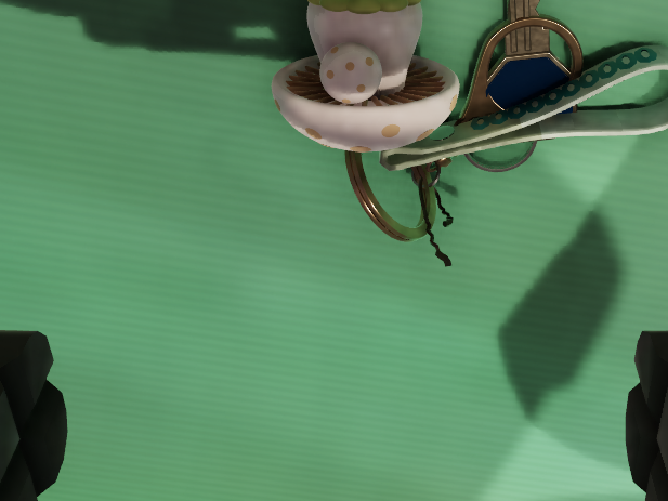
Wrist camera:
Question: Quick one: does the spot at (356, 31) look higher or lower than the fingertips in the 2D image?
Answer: higher

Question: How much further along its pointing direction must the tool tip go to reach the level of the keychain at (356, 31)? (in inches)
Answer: 4.2

